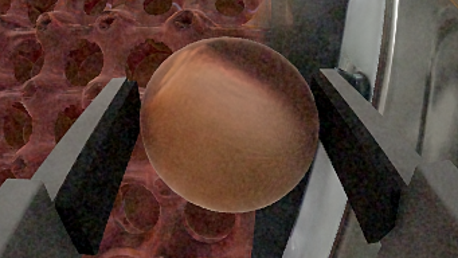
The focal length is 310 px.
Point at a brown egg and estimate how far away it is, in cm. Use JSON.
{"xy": [239, 135], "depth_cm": 5.4}
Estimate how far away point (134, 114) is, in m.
0.075
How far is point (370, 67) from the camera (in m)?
0.238
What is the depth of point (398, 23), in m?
0.213
